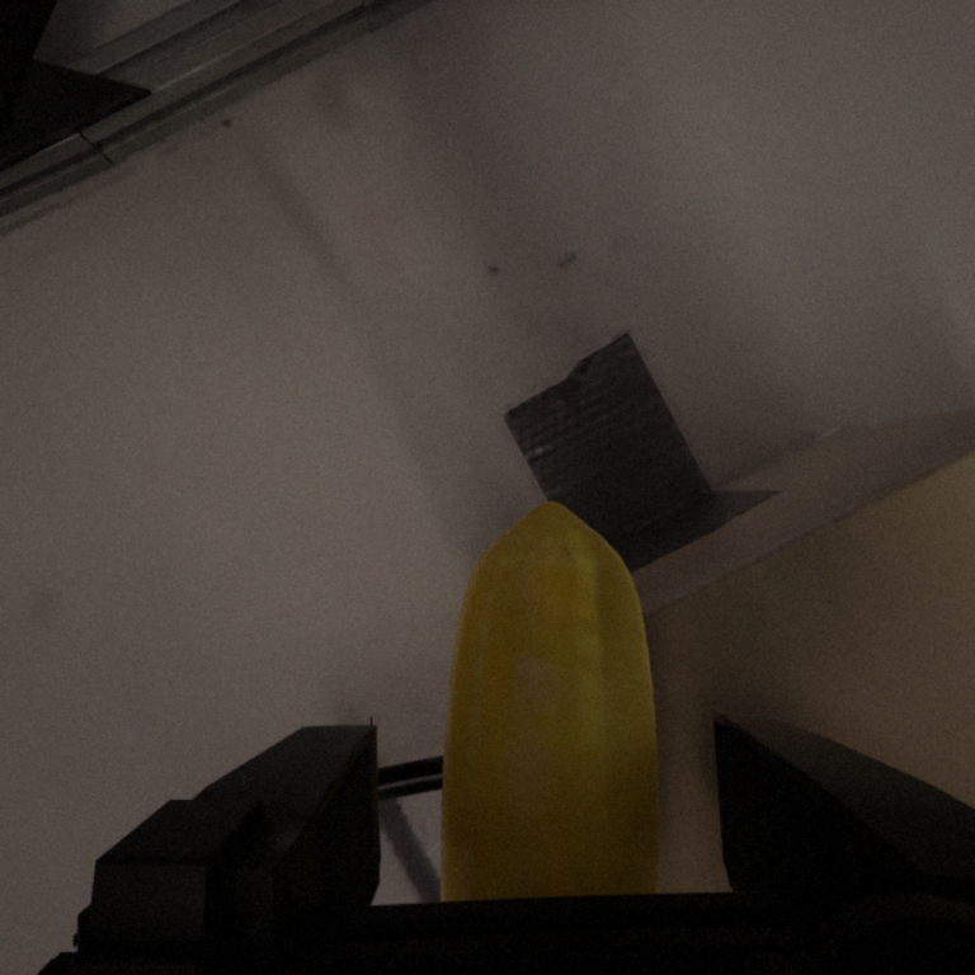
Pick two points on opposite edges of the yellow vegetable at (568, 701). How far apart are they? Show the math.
Physical span ≈ 2.9 cm
Endpoints: (446, 701), (653, 701)
Span in the image = 653 − 446 = 207 px
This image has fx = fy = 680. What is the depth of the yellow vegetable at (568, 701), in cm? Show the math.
Depth = focal length × physical span / span in the image = 680 × 2.9 / 207 = 9.5 cm
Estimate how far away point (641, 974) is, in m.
0.061
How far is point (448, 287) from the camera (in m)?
0.224
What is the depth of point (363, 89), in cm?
22.4
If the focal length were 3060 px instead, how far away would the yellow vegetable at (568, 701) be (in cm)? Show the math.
Depth = focal length × physical span / span in the image = 3060 × 2.9 / 207 = 42.9 cm
